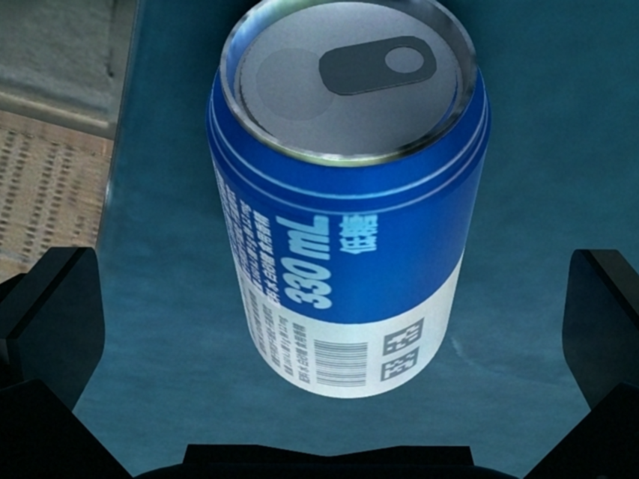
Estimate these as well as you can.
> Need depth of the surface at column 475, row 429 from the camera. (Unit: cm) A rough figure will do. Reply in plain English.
The surface at column 475, row 429 has a depth from the camera of 44 cm.
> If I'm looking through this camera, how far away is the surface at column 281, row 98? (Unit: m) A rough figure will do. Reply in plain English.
Relative to the camera, the surface at column 281, row 98 sits at a depth of 0.17 m.
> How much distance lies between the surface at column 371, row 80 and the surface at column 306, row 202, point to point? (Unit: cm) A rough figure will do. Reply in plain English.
The segment joining the surface at column 371, row 80 and the surface at column 306, row 202 has a length of 3 cm.
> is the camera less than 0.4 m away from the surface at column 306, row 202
yes
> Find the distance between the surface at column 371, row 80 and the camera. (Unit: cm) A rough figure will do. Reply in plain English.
The surface at column 371, row 80 lies at roughly 17 cm from the camera.
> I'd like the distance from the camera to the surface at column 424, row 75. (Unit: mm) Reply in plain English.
From the lens, the surface at column 424, row 75 is about 171 mm away.
